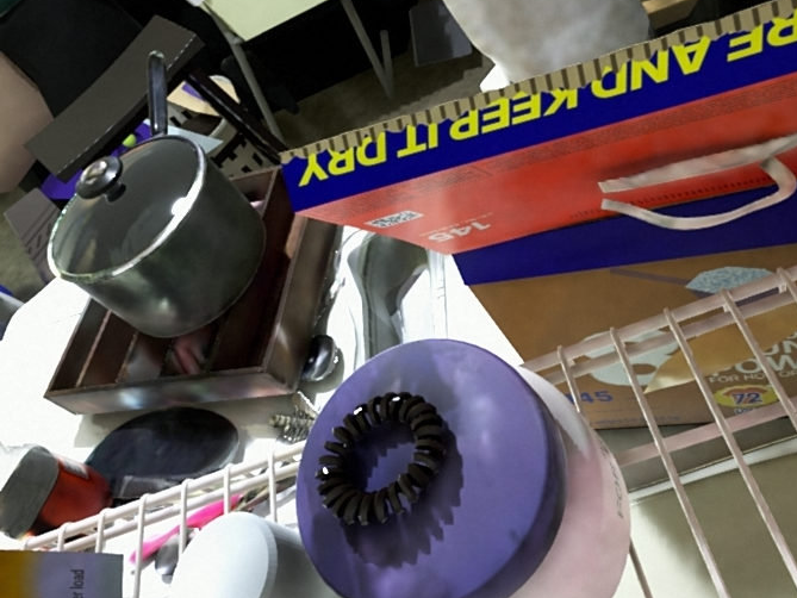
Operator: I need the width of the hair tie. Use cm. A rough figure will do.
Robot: 4 cm
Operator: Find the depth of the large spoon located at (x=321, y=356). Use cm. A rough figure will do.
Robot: 80 cm
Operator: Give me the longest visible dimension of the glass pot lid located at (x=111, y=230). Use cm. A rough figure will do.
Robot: 19 cm
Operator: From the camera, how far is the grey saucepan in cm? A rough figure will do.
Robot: 79 cm
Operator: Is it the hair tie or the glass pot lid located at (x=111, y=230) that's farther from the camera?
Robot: The glass pot lid
